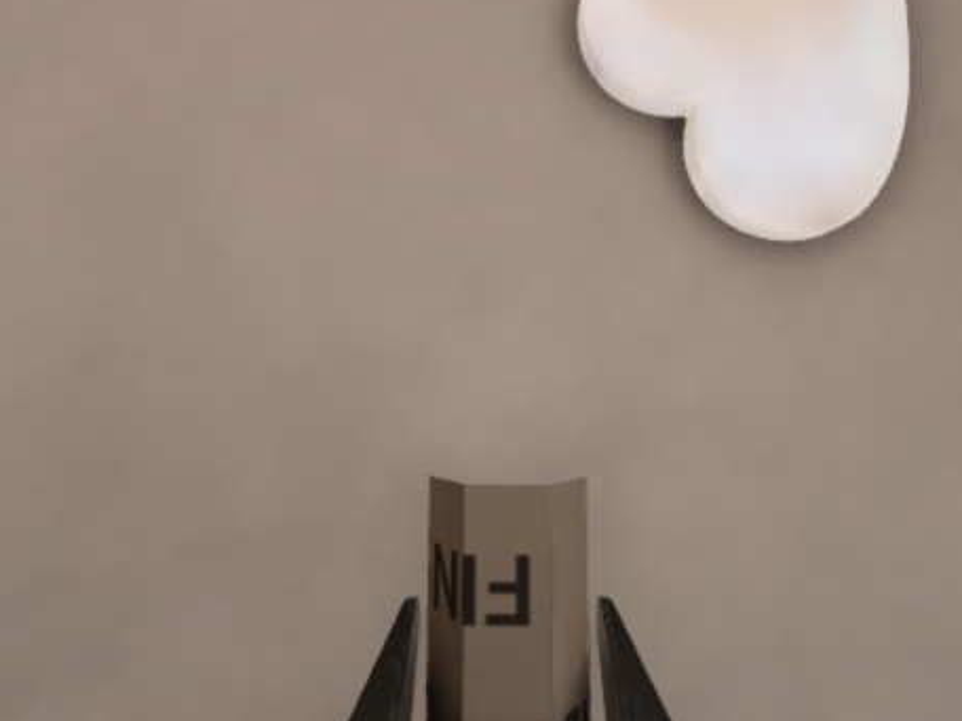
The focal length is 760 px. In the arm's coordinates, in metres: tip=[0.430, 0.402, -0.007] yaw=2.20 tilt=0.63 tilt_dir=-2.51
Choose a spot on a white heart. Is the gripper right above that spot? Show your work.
White heart: pixel (796, 13)
Spot straight below the gripper: (506, 535)
Error right in the image ≈ 0.072 m
Error up in the image ≈ 0.126 m
Image right, in the arm's axes = (cos(yaw), sin(yaw)) = (cos(2.20), sin(2.20)) = (-0.589, 0.808)
Image up, in the arm's axes = (-sin(yaw), cos(yaw)) = (-0.808, -0.589)
Move = error right × image right + error up × image up = 0.072 × (-0.589, 0.808) + 0.126 × (-0.808, -0.589) = (-0.144, -0.016) m
Target = tip + move = (0.430, 0.402) + (-0.144, -0.016) = (0.286, 0.386) m
Distance to move = √((-0.144)² + (-0.016)²) = 0.145 m
Lined up (within 0.02 m)? 0.145 ≥ 0.02, so no
